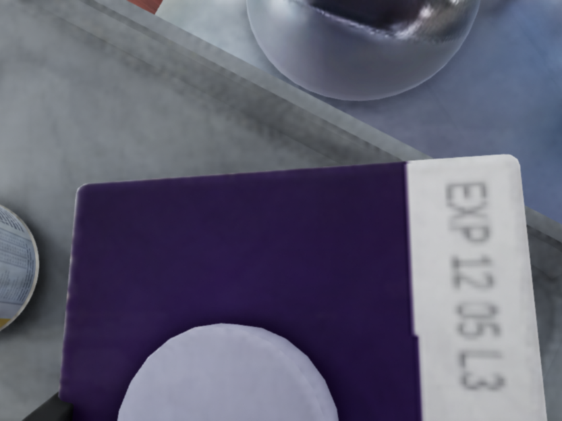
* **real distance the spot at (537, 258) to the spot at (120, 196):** 26.0 cm
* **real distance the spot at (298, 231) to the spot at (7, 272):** 21.0 cm
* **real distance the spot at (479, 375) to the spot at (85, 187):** 7.3 cm
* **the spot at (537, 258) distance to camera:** 30.2 cm
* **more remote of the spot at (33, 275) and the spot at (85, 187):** the spot at (33, 275)
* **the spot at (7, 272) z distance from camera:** 25.6 cm
